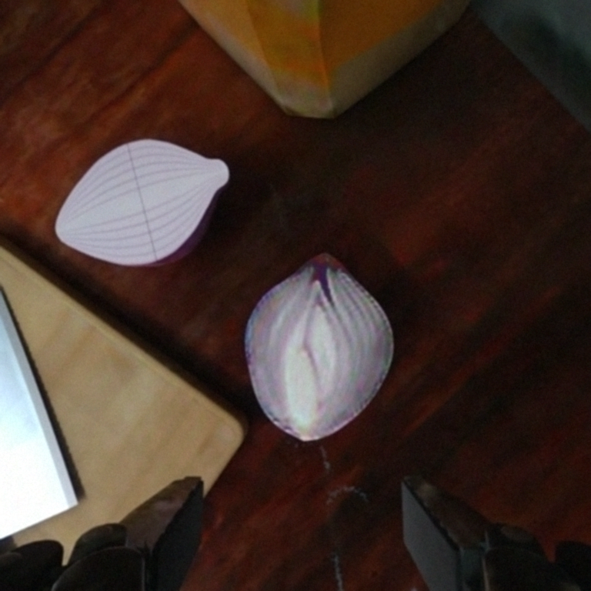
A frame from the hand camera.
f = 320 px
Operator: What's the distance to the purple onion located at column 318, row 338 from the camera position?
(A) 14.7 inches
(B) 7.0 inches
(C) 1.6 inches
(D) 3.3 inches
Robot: B
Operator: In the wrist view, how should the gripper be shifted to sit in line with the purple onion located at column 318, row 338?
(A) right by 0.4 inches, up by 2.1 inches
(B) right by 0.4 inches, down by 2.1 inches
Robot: A
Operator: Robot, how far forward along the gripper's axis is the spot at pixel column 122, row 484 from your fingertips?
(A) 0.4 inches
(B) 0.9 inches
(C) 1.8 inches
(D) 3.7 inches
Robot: D
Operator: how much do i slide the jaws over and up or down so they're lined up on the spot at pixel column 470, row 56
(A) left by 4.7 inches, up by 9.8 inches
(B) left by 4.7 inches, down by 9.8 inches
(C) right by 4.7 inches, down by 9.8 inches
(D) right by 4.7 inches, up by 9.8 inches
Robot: D
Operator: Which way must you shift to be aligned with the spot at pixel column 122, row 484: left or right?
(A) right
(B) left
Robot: B
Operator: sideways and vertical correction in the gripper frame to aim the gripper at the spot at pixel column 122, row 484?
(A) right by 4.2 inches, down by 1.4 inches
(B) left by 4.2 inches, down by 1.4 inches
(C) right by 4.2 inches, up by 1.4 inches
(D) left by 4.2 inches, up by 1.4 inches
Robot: B
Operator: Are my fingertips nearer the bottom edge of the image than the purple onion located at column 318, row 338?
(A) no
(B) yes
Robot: B
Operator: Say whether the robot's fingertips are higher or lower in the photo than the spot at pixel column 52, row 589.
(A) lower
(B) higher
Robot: B
